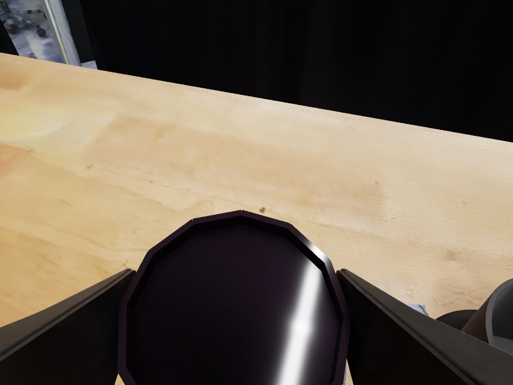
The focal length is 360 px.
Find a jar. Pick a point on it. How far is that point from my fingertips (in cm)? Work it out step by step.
Where the fingertips would meet: pixel (231, 278), depth ≈ 11.0 cm
Jar: pixel (247, 319), depth ≈ 9.8 cm
Forward = object depth − fingertip depth = 9.8 − 11.0 = -1.2 cm
Right of the fingertips ≈ 0.5 cm
Down from the fingertips ≈ 0.7 cm
Distance = √(forward² + right² + down²) = √((-1.2)² + 0.5² + 0.7²) = 1.5 cm
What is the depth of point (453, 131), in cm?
67.4
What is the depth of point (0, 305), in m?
0.229
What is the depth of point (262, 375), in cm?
8.9
